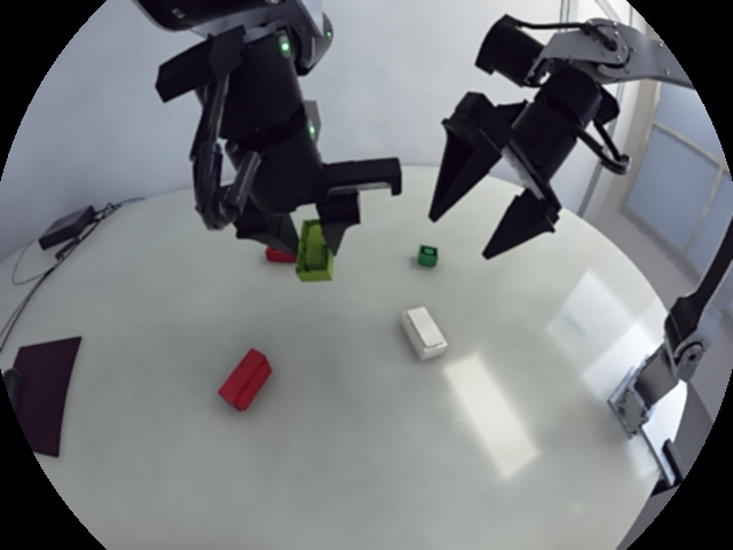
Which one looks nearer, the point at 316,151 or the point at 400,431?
the point at 316,151

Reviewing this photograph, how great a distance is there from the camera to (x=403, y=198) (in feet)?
2.128

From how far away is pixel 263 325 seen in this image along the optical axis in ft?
1.037

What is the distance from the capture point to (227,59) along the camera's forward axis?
2.70 inches

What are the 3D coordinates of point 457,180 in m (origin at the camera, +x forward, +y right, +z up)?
(0.174, 0.066, 0.069)

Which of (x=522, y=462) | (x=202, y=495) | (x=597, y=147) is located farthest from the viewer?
(x=522, y=462)

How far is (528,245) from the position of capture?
53.6cm

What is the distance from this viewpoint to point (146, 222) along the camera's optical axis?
498mm

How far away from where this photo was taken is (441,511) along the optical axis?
163 mm

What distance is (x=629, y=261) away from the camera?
570mm

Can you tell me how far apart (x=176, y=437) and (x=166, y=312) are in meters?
0.195

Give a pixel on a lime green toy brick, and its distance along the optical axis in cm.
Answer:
[316,256], 24.1 cm

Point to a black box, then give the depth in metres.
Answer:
[77, 224], 0.424 metres

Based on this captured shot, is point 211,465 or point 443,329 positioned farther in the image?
point 443,329

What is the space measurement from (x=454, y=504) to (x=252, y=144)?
0.329 metres

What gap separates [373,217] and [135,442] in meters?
0.571

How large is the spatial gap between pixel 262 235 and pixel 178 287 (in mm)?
280

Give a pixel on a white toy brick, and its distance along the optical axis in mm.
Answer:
(423, 322), 311 mm

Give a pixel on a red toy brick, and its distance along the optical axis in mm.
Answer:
[243, 378], 225 mm

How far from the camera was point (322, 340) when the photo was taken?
309 mm

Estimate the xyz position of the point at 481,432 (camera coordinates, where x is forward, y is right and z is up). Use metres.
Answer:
(0.226, 0.124, -0.170)
